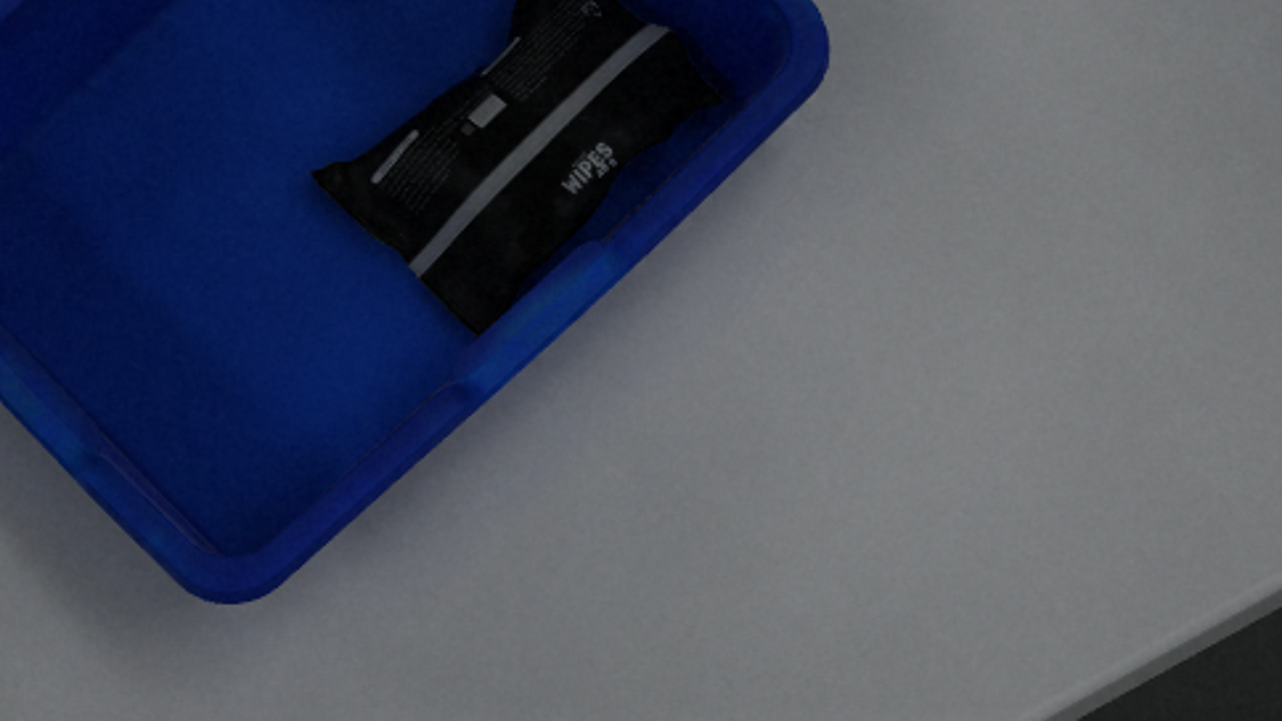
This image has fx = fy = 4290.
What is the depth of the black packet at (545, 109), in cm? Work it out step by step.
Actual size ≈ 12.9 cm
Edge pixels: (400, 252), (639, 18)
Size in pixels = √((639 − 400)² + (252 − 18)²) = 334 px
Depth = focal length × actual size ÷ size in pixels = 4290 × 12.9 ÷ 334 = 165.7 cm
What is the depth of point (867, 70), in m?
1.67
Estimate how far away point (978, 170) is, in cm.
165.3
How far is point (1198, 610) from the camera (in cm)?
159.0
